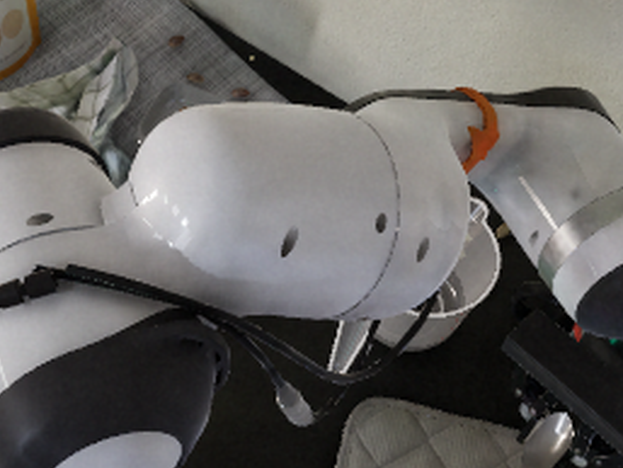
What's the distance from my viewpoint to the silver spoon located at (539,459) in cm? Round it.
roughly 105 cm
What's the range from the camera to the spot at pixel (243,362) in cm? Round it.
roughly 120 cm
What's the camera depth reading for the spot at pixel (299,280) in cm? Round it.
roughly 58 cm
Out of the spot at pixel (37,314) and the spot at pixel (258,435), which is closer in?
the spot at pixel (37,314)
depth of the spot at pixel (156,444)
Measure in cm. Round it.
roughly 54 cm
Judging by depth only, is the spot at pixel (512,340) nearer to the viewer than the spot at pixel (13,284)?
no
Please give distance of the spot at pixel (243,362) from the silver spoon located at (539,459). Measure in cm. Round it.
roughly 31 cm
